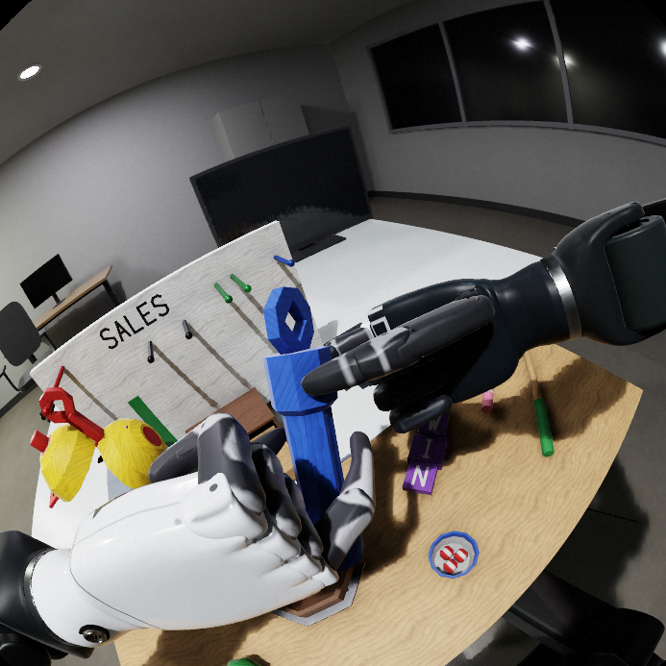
Does the camera see the yellow rounded shell at (76, 443) from a shorter distance than the stick at (538, 399)?
A: Yes
B: No
A
Does the camera see the spot at (227, 438) from a shorter distance than the spot at (250, 629)?
A: No
B: Yes
B
Does the camera see the spot at (267, 652) from a shorter distance than the spot at (615, 420)?
A: No
B: Yes
B
Does the camera see the purple lettered bar at (424, 473) from a shorter distance than the spot at (219, 512)?
A: No
B: Yes
A
Does the camera see the spot at (267, 484) from a shorter distance than the spot at (236, 544)?
A: Yes
B: No
B
Next, the distance between the spot at (227, 438) and the stick at (538, 399).
A: 40.3 cm
B: 82.0 cm
A
